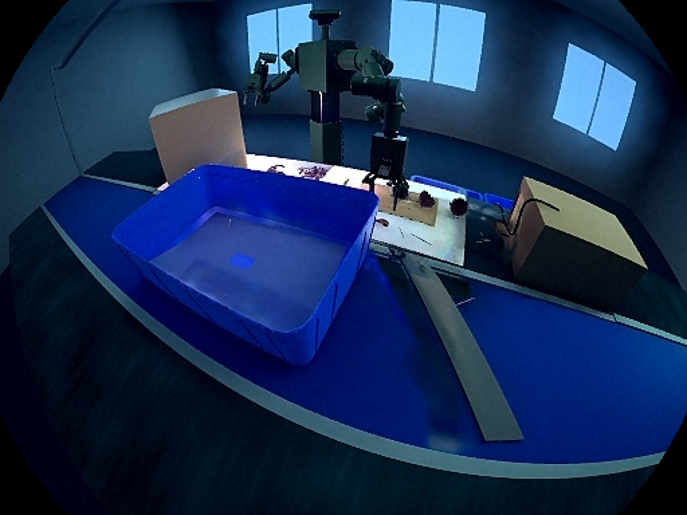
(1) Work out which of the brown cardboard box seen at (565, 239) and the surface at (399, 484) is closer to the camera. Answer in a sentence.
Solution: It's the surface at (399, 484).
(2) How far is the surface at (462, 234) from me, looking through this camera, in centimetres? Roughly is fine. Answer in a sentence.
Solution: It's about 79 cm away.
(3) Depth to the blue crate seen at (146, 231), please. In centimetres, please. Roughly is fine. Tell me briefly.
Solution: Looks like 64 cm.
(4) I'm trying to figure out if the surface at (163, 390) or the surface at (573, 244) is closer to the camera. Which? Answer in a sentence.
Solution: The surface at (163, 390) sits closer.
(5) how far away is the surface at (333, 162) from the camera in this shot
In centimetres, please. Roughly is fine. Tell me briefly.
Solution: Looks like 152 cm.
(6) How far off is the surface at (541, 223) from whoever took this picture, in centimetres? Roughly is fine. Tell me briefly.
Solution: 53 cm.
